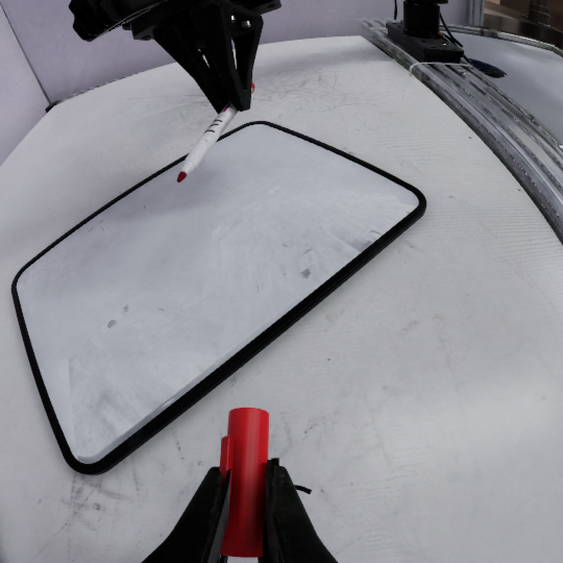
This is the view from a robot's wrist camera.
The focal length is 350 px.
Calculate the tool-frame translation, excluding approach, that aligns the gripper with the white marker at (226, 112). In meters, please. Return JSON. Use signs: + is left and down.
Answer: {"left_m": 0.019, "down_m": -0.116}
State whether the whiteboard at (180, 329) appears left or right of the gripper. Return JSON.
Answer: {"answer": "left"}
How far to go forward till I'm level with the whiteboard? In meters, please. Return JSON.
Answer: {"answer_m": 0.115}
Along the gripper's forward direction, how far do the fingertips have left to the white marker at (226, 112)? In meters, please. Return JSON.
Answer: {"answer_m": 0.173}
